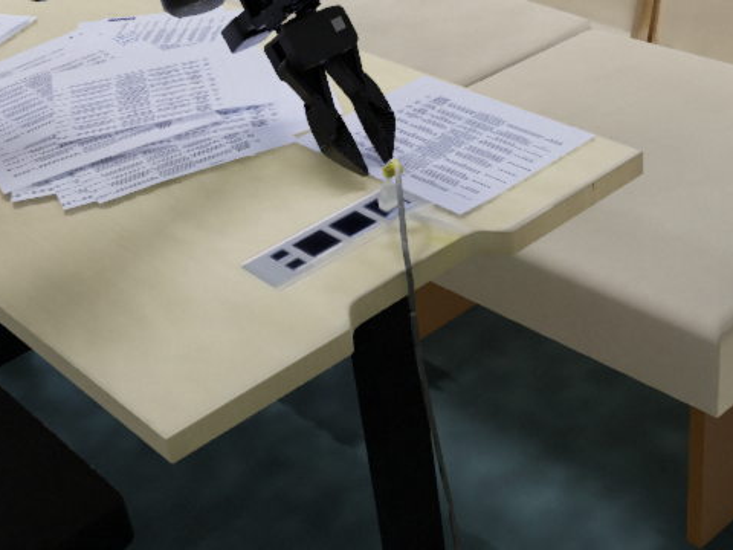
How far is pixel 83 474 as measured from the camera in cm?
170.0

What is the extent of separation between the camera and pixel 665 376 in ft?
5.549

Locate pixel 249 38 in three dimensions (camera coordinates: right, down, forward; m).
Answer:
(-0.129, -0.260, 1.400)

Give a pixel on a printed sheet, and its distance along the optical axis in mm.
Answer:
(34, 162), 1463 mm

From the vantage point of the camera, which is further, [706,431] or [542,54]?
[542,54]

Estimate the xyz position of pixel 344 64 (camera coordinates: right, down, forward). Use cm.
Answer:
(-2.3, -22.1, 133.8)

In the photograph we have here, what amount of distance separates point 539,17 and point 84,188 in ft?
4.373

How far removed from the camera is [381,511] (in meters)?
1.430

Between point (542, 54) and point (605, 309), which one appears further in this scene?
point (542, 54)

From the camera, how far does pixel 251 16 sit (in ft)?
4.487

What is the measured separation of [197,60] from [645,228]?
2.177 ft

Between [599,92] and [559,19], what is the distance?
35.9 centimetres

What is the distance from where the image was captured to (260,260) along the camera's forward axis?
4.086 feet

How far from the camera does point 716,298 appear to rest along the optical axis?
5.365ft

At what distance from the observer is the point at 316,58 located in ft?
4.288

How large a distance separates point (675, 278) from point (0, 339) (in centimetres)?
134.3

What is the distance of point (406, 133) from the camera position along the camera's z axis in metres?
1.427

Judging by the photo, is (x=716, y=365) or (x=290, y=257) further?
(x=716, y=365)
